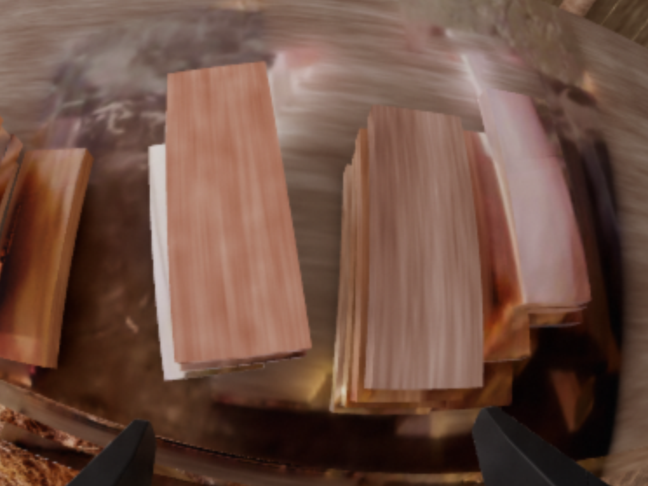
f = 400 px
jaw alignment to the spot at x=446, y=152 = right: 11.4 cm, then up: 3.6 cm
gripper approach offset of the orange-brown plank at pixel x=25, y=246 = 20.9 cm
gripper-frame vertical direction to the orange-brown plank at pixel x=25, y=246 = down
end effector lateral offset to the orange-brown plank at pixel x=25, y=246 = left: 22.9 cm
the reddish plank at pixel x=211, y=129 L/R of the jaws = left
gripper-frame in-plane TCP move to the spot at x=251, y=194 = left: 2.4 cm, then up: 1.6 cm
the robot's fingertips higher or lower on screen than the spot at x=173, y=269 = lower
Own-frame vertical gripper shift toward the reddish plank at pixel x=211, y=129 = up
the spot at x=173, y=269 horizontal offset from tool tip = left: 6.7 cm
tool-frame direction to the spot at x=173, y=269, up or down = down
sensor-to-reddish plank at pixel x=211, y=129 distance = 25.1 cm
